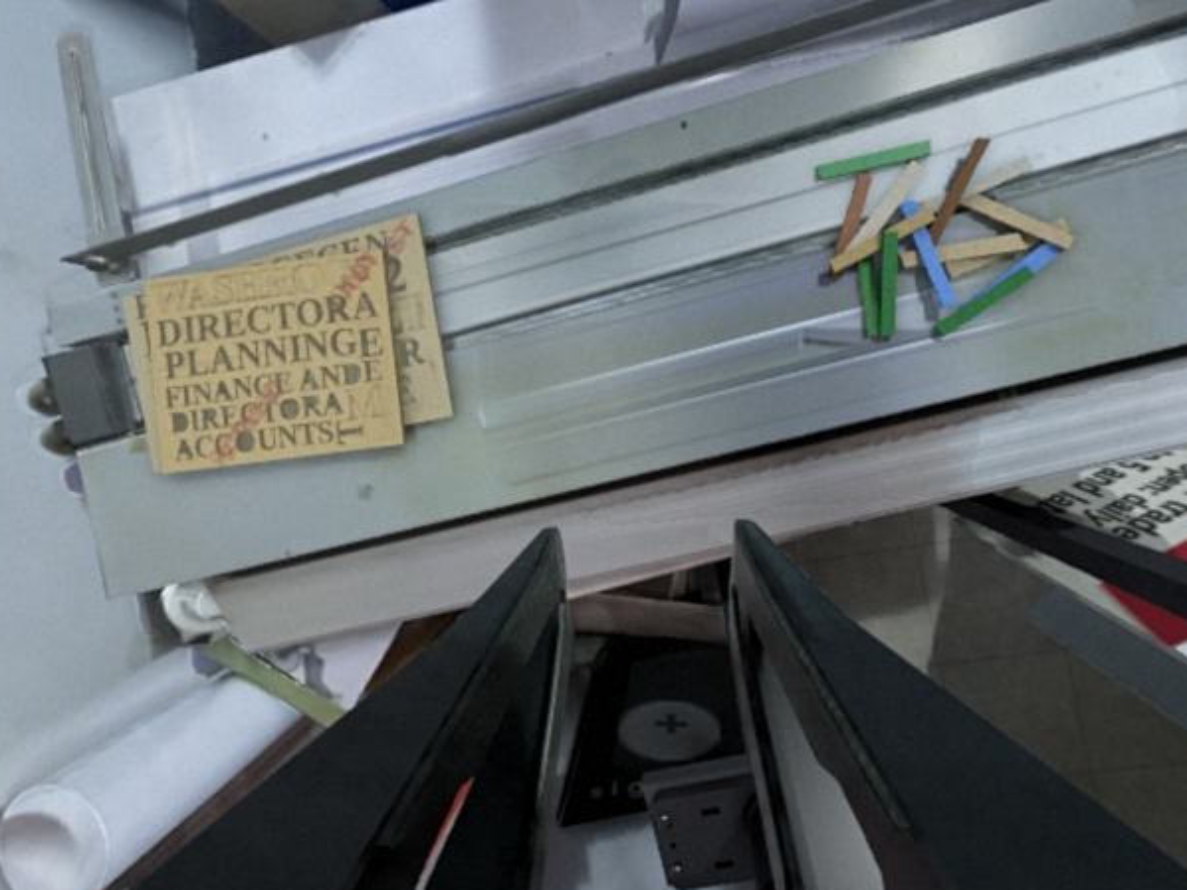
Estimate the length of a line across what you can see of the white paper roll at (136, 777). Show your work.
Actual size ~ 10.0 cm
Endpoints: (106, 741), (177, 824)
Size in the image = sqrt((177 - 106)**2 + (824 - 741)**2) = 109 px
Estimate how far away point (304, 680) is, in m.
0.514
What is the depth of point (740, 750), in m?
0.881
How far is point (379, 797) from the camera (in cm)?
3.9
